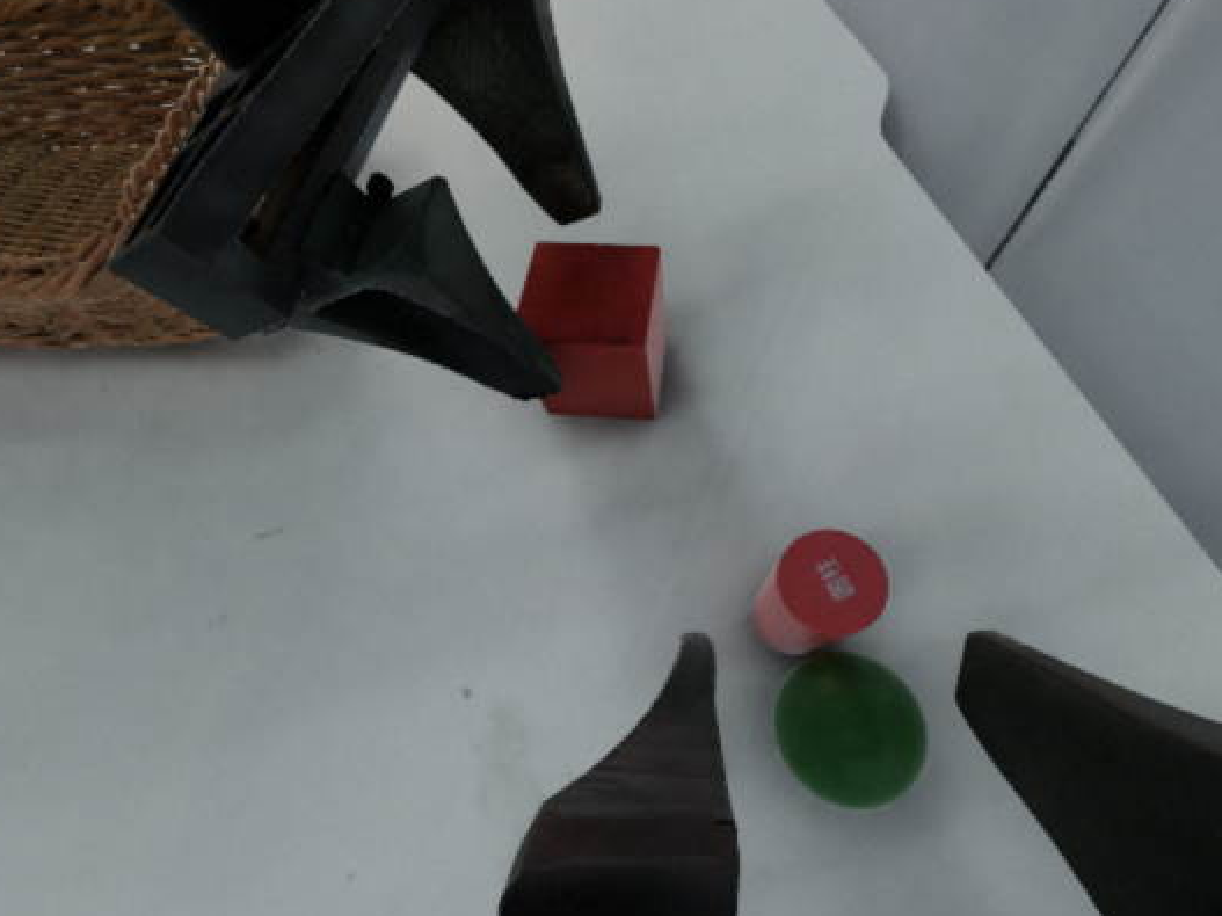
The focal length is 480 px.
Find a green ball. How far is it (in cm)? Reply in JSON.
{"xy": [849, 729], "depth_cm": 12.7}
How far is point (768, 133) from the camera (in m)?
0.281
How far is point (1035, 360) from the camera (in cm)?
21.8
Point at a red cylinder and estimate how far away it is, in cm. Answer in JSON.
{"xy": [831, 576], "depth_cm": 12.5}
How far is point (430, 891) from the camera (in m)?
0.155
